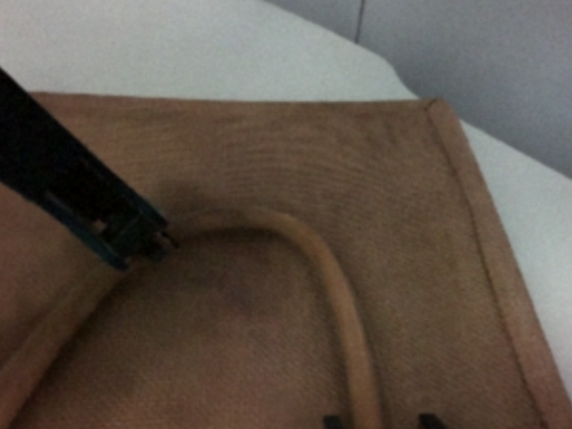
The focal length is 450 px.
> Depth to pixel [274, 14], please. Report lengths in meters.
0.464
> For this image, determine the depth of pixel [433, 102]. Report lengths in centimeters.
32.5
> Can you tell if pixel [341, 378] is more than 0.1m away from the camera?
Yes.
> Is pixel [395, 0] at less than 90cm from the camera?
Yes.
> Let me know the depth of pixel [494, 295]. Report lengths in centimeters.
22.9
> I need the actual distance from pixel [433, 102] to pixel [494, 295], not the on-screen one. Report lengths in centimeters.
15.4
